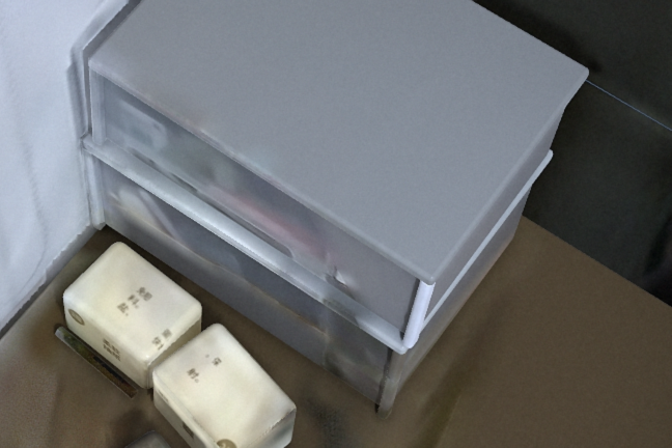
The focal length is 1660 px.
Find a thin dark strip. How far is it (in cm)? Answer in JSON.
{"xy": [103, 367], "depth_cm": 182.0}
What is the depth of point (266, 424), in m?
1.71
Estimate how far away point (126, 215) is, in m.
1.86
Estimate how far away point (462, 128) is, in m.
1.60
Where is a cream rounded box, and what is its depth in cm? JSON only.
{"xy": [137, 323], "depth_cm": 176.9}
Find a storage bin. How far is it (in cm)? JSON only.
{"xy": [313, 122], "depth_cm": 159.5}
